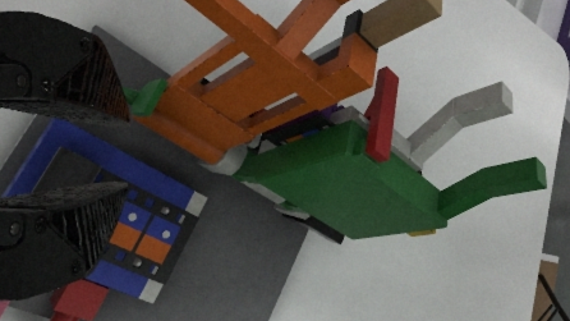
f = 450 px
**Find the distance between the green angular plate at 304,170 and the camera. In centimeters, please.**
roughly 25.7 centimeters

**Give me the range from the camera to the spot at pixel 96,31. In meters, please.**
roughly 0.285 meters

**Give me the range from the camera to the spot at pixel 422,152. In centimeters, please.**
roughly 26.4 centimeters

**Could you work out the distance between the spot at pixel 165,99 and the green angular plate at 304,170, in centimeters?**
roughly 9.1 centimeters

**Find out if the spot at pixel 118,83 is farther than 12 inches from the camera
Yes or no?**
no

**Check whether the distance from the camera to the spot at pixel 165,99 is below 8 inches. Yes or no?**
no

